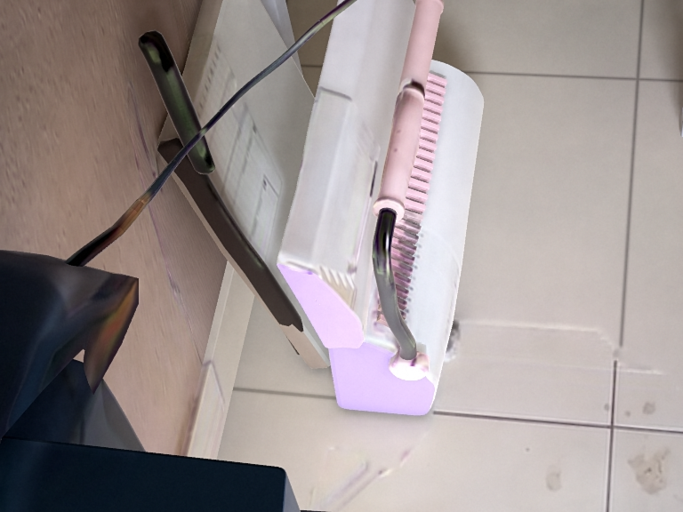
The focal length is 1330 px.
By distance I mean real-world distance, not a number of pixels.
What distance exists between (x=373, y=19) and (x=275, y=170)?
178 mm

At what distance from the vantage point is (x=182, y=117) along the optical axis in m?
1.101

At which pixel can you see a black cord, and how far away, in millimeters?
(144, 201), 618 millimeters

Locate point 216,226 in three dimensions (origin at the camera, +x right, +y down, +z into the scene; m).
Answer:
(-0.114, -0.027, 1.214)

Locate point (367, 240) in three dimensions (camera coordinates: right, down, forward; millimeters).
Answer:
(24, -14, 1227)

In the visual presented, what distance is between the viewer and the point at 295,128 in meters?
1.373

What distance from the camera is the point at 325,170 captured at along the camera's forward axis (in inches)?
46.91

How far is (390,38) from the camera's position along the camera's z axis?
133.1 centimetres

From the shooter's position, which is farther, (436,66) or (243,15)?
(436,66)

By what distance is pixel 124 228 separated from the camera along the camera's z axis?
601mm

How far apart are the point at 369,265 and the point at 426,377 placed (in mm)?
134

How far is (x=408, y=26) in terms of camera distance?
137.2cm

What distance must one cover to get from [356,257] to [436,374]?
0.169 meters

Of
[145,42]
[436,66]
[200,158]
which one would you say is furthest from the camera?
[436,66]

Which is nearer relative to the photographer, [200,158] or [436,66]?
[200,158]

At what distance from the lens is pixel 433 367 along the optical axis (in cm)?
129.3

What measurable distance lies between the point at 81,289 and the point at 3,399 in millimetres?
61

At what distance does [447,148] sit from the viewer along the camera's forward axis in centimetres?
140.1
